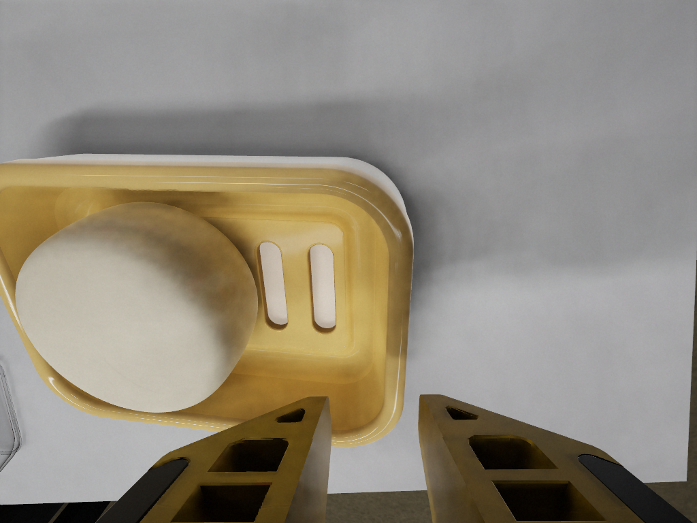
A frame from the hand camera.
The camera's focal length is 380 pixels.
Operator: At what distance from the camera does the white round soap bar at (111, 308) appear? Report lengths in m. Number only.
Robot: 0.098
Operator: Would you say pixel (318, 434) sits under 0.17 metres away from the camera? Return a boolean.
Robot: True
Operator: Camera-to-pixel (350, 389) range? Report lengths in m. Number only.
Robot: 0.138
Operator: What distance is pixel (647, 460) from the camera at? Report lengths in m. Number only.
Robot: 0.151
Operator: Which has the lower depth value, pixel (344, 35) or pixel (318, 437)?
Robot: pixel (318, 437)
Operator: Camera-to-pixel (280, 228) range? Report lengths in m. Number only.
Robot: 0.123
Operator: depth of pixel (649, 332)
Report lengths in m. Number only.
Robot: 0.127
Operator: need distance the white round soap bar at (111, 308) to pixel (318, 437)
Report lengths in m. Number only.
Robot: 0.065
